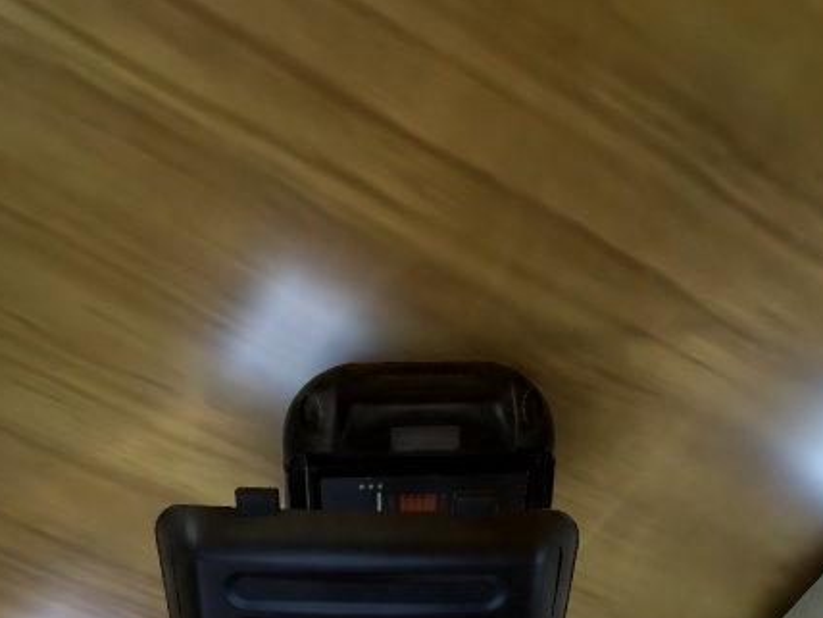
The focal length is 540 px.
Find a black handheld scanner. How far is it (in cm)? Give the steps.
Location: (333, 418)
Edges: (281, 435), (555, 435)
Apparent size = 555 - 281 = 274 px
Physical size ≈ 6.5 cm
Depth = focal length * physical size / apparent size = 540 * 6.5 / 274 = 12.8 cm
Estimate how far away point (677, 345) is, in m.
0.145
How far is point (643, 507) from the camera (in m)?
0.162
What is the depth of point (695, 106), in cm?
12.6
